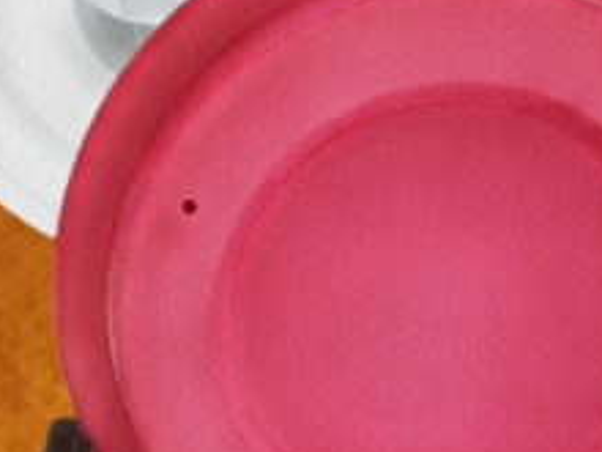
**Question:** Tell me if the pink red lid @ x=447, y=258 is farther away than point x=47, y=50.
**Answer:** No

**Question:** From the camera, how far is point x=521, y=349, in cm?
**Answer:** It's roughly 14.1 cm from the lens.

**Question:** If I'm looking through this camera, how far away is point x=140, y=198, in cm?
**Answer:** I'd estimate 12.6 cm.

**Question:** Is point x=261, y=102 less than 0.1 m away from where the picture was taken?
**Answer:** No

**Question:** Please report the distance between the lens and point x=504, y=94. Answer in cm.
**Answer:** The camera is 12.9 cm from point x=504, y=94.

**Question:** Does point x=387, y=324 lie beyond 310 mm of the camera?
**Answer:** No

